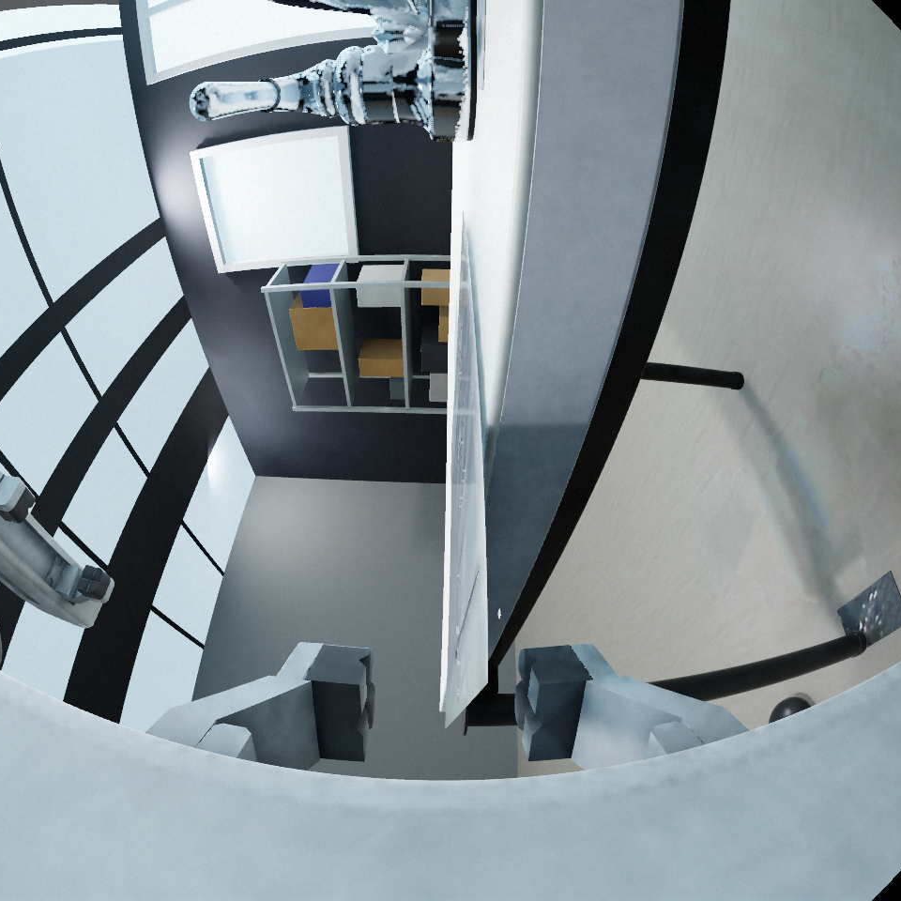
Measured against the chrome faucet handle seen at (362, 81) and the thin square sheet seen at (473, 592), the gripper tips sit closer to the thin square sheet.
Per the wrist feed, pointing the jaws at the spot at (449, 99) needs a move up.
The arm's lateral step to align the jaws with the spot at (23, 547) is 10 inches left.
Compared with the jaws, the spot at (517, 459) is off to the right.
